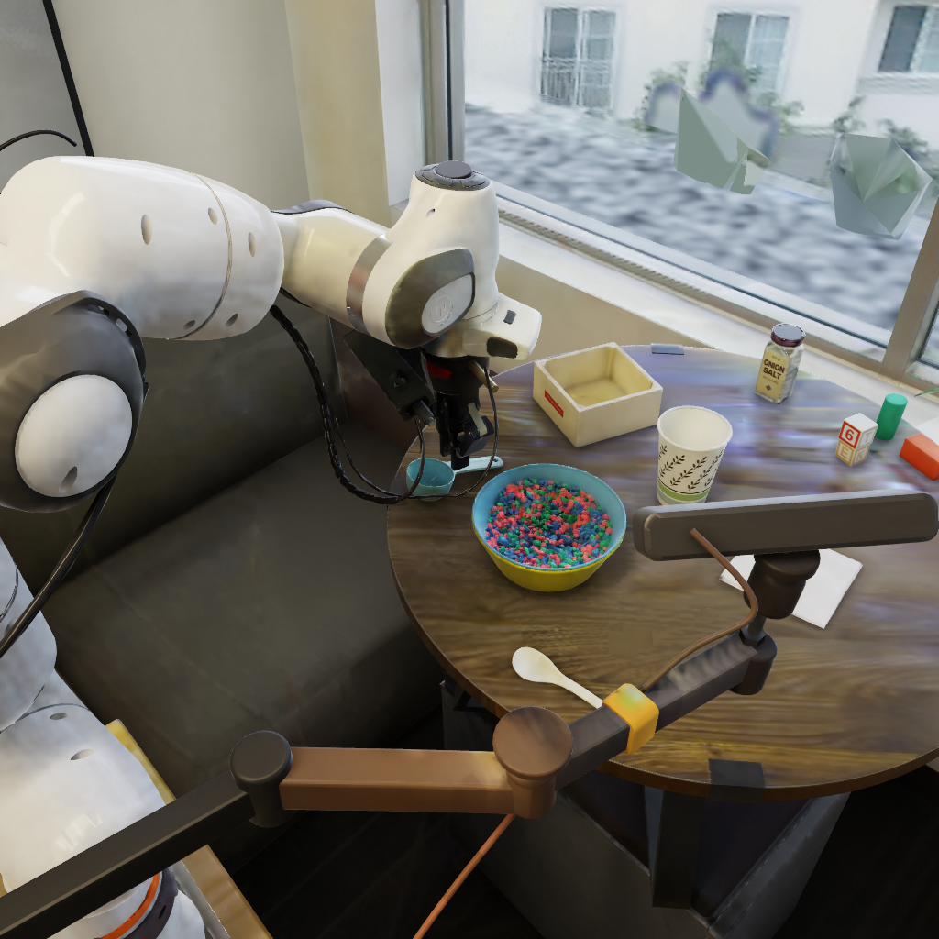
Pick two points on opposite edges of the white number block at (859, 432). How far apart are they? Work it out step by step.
True span ≈ 4.9 cm
Edges: (842, 421), (872, 441)
Span in pixels = √((872 − 842)² + (441 − 421)²) = 36 px
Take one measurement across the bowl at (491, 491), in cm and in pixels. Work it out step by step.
True span ≈ 17.5 cm
Edges: (472, 517), (626, 517)
Span in pixels = 626 − 472 = 154 px
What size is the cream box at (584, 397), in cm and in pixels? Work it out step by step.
True span ≈ 16.1 cm
Edges: (542, 408), (654, 379)
Span in pixels = √((654 − 542)² + (408 − 379)²) = 116 px
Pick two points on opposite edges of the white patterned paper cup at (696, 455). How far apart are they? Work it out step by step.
True span ≈ 7.5 cm
Edges: (658, 455), (722, 455)
Span in pixels = 722 − 658 = 64 px
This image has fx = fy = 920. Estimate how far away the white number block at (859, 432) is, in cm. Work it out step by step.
Distance from the camera = focal length × true span ÷ span in pixels = 920 × 4.9 ÷ 36 = 125.2 cm
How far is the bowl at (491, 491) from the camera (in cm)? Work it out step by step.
Distance from the camera = focal length × true span ÷ span in pixels = 920 × 17.5 ÷ 154 = 104.5 cm
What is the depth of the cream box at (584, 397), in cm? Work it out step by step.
Distance from the camera = focal length × true span ÷ span in pixels = 920 × 16.1 ÷ 116 = 127.7 cm
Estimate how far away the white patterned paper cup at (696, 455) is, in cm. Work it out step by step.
Distance from the camera = focal length × true span ÷ span in pixels = 920 × 7.5 ÷ 64 = 107.8 cm
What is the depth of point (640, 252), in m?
2.049
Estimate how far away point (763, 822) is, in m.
1.280
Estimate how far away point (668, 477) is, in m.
1.114
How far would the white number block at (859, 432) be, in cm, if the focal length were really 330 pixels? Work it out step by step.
Distance from the camera = focal length × true span ÷ span in pixels = 330 × 4.9 ÷ 36 = 44.9 cm
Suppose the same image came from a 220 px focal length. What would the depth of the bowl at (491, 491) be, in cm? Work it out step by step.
Distance from the camera = focal length × true span ÷ span in pixels = 220 × 17.5 ÷ 154 = 25.0 cm
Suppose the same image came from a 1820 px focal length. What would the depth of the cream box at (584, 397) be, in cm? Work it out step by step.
Distance from the camera = focal length × true span ÷ span in pixels = 1820 × 16.1 ÷ 116 = 252.6 cm
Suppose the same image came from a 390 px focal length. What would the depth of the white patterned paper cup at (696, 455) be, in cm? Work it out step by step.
Distance from the camera = focal length × true span ÷ span in pixels = 390 × 7.5 ÷ 64 = 45.7 cm
